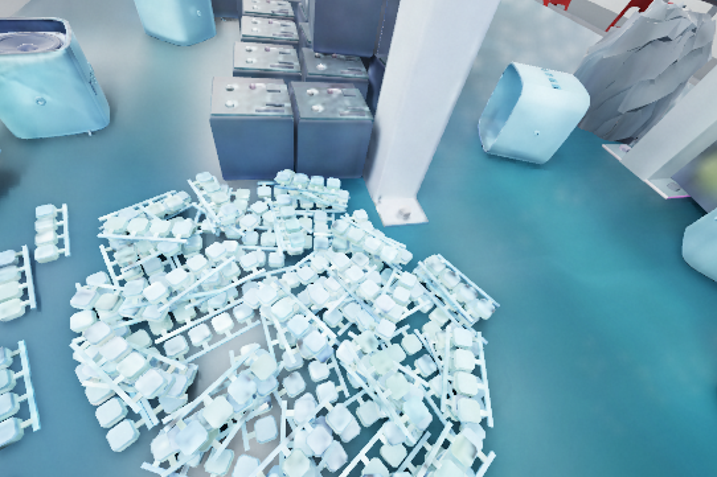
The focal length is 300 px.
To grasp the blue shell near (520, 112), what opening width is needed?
101 mm

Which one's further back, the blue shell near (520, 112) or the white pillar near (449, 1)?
the blue shell

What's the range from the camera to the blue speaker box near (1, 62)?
213 mm

